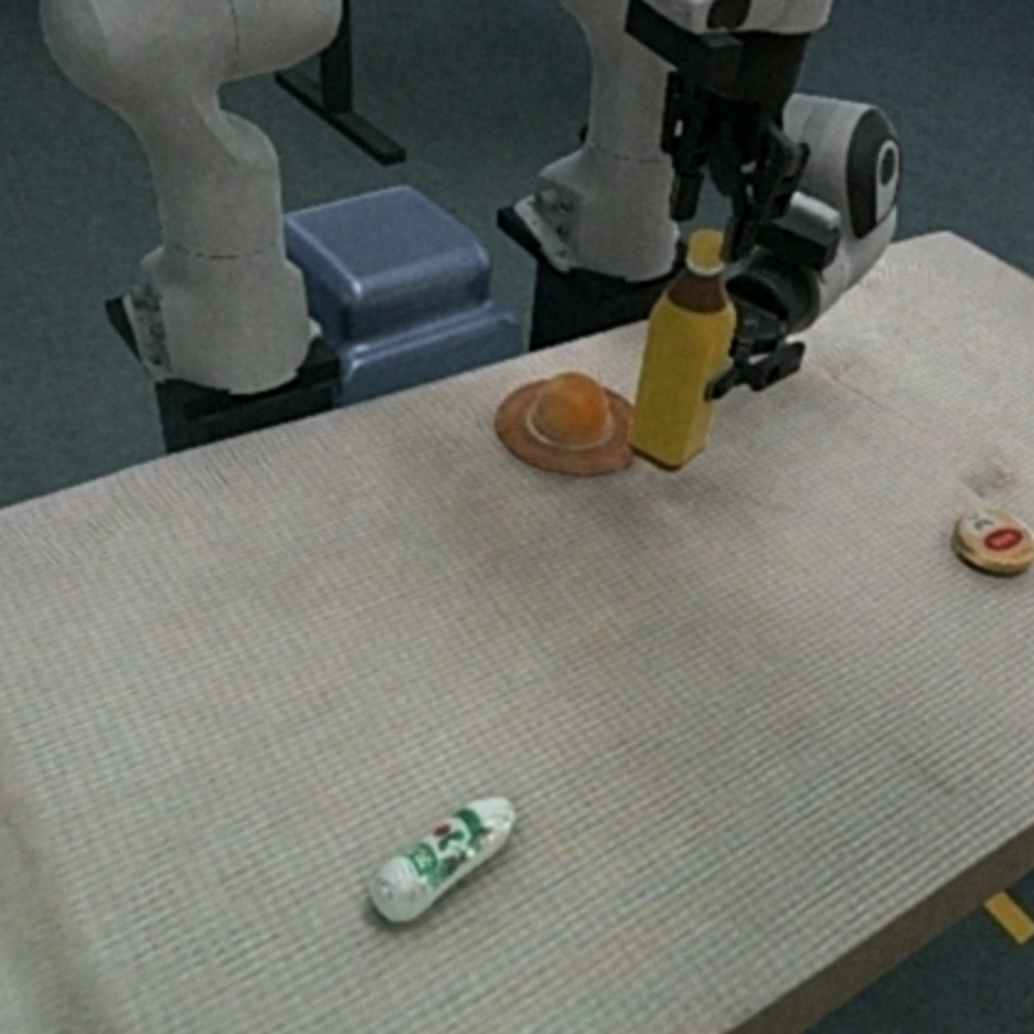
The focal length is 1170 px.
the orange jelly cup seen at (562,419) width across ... 7.9 cm
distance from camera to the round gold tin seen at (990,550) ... 111.1 cm
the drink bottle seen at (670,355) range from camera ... 95.2 cm
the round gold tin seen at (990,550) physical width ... 7.8 cm
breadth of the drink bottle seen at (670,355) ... 6.2 cm
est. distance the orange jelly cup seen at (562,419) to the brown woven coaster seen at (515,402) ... 8.1 cm
